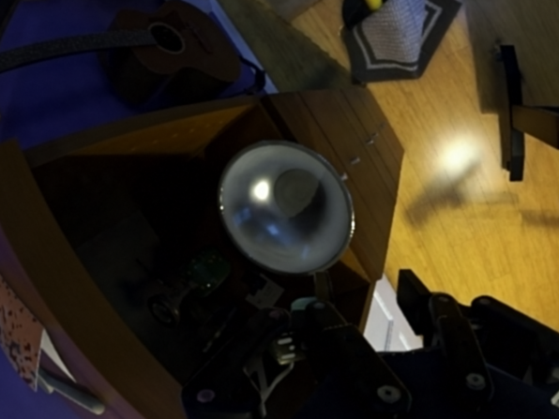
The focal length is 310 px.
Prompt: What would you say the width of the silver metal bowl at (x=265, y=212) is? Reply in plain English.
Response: roughly 0.195 m

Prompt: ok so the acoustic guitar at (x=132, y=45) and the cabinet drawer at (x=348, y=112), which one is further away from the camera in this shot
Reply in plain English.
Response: It would be the cabinet drawer.

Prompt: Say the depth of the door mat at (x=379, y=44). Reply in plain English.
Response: Approximately 1.171 m.

